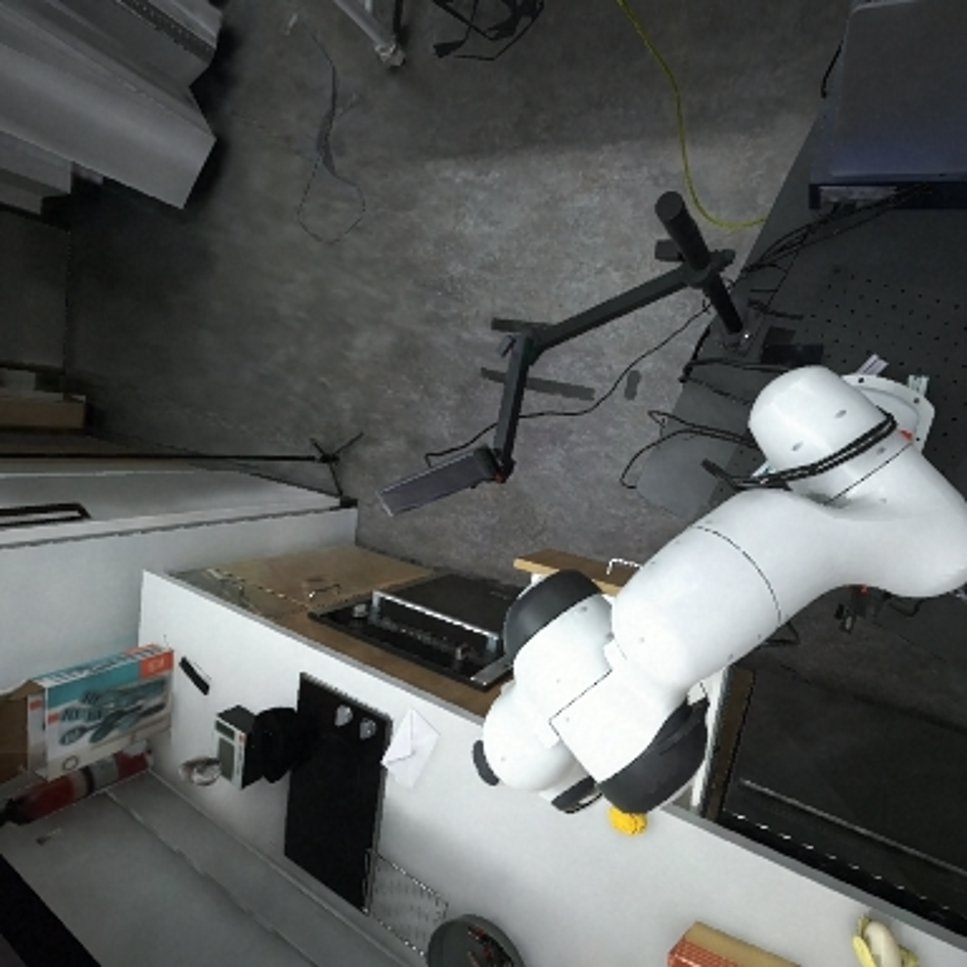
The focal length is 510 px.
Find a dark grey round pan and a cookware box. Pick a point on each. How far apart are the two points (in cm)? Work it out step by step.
Dark grey round pan: at (452, 953), depth ≈ 108.2 cm
Cookware box: at (71, 701), depth ≈ 130.1 cm
Difference across the image ≈ 109.6 cm
Depth difference = 130.1 − 108.2 = 21.9 cm
Distance = √(difference across the image² + depth difference²) = √(109.6² + 21.9²) = 111.8 cm
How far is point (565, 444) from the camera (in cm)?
188.9
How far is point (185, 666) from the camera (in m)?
1.466
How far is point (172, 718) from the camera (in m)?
1.519
